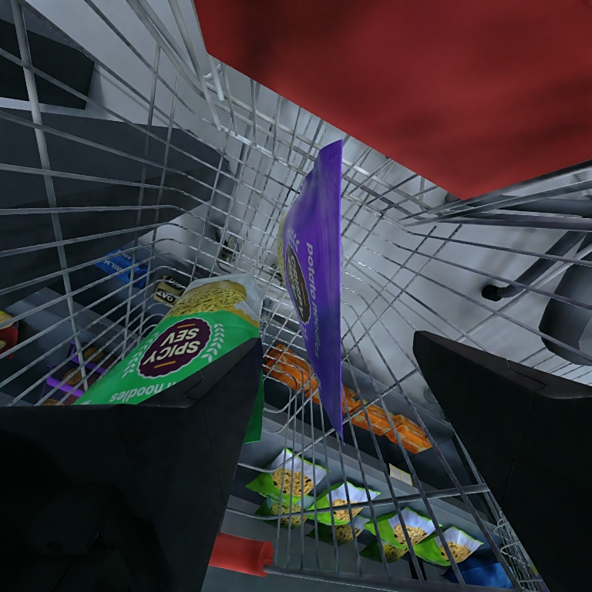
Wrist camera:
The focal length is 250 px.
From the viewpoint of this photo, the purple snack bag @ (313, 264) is 6.6 inches away.
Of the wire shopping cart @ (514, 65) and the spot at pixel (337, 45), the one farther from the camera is the spot at pixel (337, 45).
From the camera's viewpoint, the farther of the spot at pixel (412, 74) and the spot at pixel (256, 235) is the spot at pixel (256, 235).
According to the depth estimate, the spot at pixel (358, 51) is 5.8 inches from the camera.
